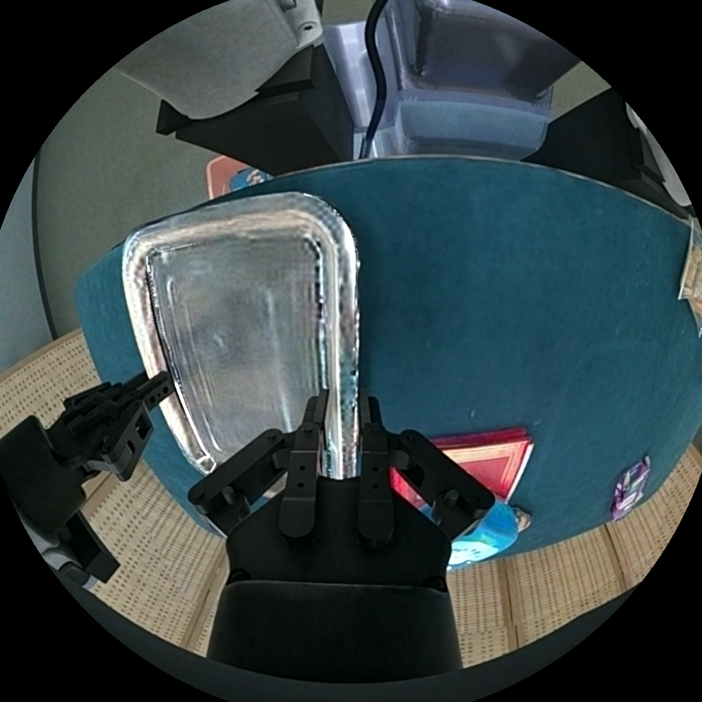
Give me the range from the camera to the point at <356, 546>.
6.9cm.
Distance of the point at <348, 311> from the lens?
13.2cm.
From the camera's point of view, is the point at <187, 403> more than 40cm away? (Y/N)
N.
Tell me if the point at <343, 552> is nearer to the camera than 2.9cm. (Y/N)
N.
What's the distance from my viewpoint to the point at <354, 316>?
13.3cm.
